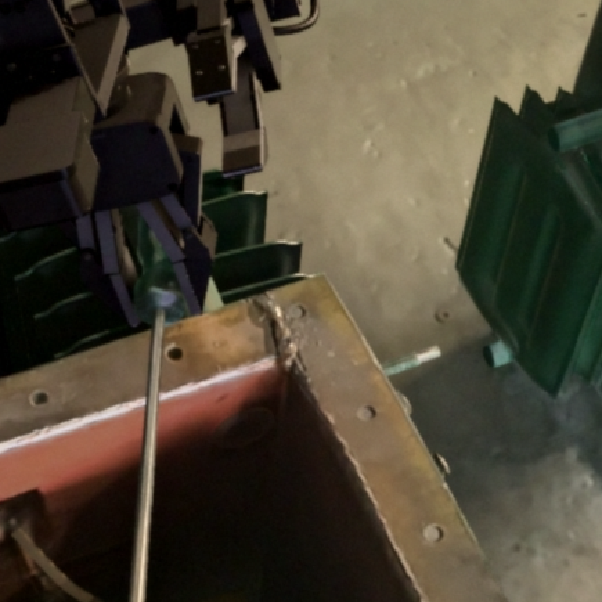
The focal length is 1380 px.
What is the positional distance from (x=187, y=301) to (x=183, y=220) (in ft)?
0.168

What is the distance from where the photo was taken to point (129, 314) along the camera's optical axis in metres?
0.780

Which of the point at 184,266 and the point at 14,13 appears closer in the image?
the point at 14,13

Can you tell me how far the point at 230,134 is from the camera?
3.067ft

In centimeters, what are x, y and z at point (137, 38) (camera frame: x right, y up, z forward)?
(-12.0, 19.3, 100.8)

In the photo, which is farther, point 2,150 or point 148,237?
point 148,237

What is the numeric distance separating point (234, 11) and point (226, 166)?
0.360ft

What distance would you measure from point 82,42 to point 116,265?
4.90 inches

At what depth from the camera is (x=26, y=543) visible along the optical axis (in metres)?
1.010

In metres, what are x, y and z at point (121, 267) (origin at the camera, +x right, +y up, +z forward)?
(-0.100, 0.019, 0.767)

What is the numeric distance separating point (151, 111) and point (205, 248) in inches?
3.52

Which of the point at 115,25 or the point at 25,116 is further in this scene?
the point at 115,25

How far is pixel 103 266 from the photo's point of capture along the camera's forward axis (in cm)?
76.2

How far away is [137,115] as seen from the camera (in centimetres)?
69.4

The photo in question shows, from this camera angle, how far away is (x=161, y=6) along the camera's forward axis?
0.986 meters

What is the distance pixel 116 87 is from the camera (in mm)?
704

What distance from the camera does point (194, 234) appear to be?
74.6cm
